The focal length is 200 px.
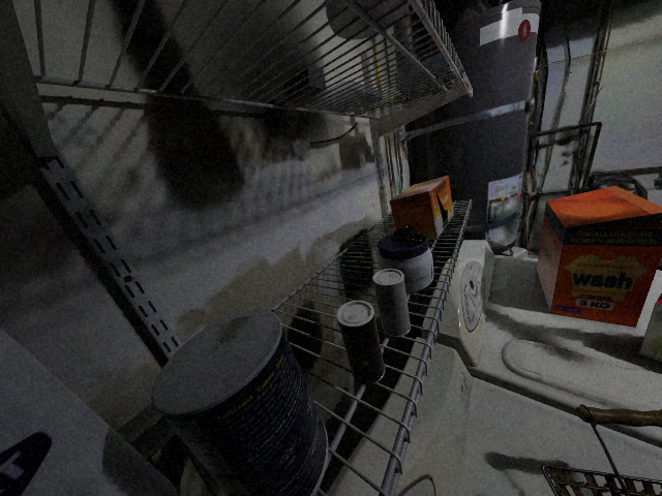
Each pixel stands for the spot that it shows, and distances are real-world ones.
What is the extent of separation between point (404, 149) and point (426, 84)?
2.275 ft

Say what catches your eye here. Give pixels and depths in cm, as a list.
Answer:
- dark canister (215, 397): 11.0 cm
- slatted basket (602, 414): 29.1 cm
- pepper shaker (362, 328): 20.7 cm
- salt shaker (391, 303): 26.7 cm
- washing machine lid (611, 392): 41.1 cm
- orange box (423, 207): 50.1 cm

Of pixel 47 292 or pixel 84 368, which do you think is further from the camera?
pixel 84 368

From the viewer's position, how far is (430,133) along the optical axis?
1.09m

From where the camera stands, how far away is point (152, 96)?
0.29m

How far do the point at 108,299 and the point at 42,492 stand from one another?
0.703 feet

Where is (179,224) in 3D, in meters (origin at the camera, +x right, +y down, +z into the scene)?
(-0.236, -0.036, 0.318)

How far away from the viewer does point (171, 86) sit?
30.3 centimetres

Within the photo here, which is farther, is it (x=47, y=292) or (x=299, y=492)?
(x=47, y=292)

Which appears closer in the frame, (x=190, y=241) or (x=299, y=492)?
(x=299, y=492)

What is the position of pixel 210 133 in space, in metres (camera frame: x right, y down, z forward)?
(-0.206, -0.195, 0.349)

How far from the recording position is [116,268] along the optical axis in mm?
251

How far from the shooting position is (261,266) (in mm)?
438

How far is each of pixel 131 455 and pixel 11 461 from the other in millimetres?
75

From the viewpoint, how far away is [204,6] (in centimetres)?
33.4

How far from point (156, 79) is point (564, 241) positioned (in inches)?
36.27

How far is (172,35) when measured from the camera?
0.30m

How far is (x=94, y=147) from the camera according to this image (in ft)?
0.81
